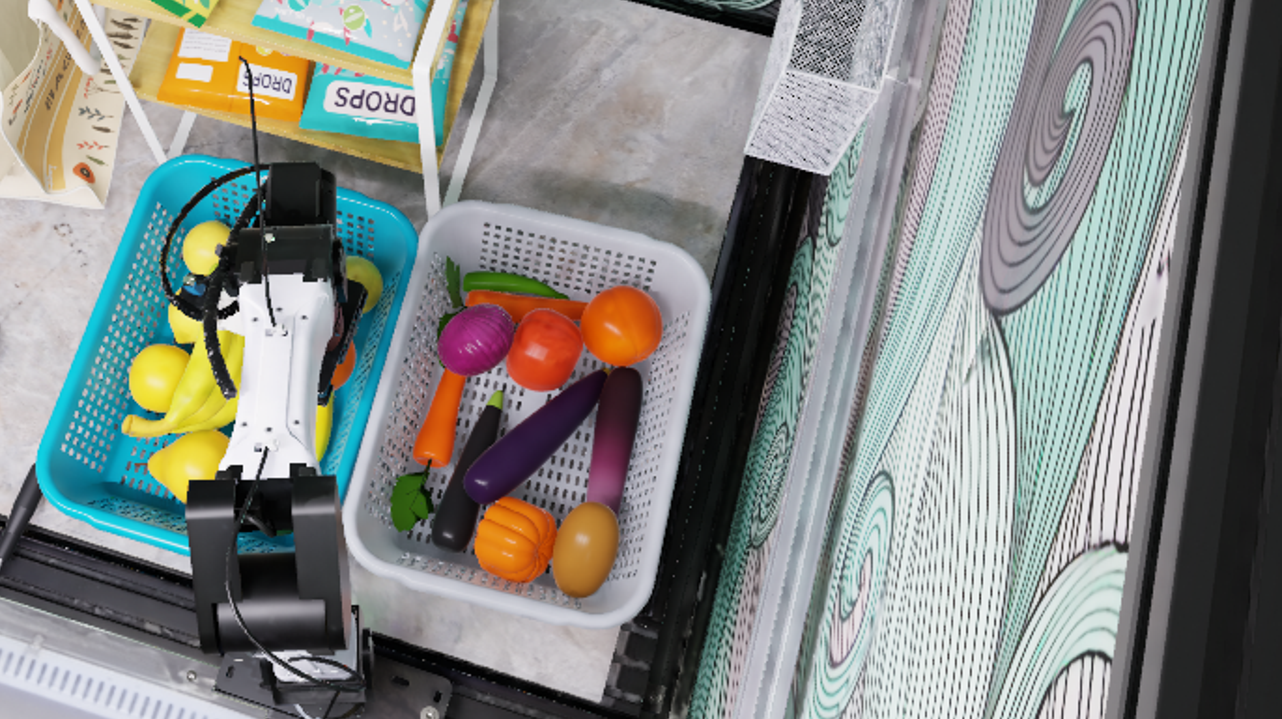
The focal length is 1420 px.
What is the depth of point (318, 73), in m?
1.265
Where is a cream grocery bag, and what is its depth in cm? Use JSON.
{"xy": [8, 75], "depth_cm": 126.0}
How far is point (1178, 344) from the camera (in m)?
0.385
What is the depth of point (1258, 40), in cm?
39.4
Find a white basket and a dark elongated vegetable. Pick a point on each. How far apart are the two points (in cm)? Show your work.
White basket: pixel (539, 598), depth ~ 119.3 cm
Dark elongated vegetable: pixel (455, 512), depth ~ 126.9 cm
Difference in the image plane ~ 9.2 cm
Depth difference = 126.9 - 119.3 = 7.6 cm
Distance = sqrt(difference in the image plane**2 + depth difference**2) = sqrt(9.2**2 + 7.6**2) = 11.9 cm
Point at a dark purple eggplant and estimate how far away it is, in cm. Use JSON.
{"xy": [535, 437], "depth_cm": 126.7}
